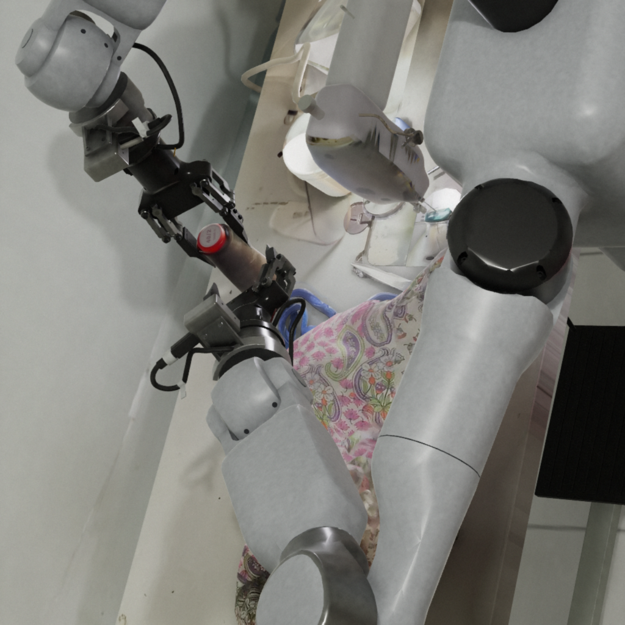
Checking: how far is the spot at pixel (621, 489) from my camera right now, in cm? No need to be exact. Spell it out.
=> two hundred thirty-three centimetres
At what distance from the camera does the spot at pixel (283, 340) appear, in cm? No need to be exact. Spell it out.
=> one hundred sixty-two centimetres
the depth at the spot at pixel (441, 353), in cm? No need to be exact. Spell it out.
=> one hundred twenty-five centimetres
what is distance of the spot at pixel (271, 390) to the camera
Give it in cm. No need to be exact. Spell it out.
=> one hundred forty-eight centimetres
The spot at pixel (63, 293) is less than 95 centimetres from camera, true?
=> no
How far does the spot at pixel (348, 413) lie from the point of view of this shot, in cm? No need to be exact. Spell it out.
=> one hundred seventy-five centimetres
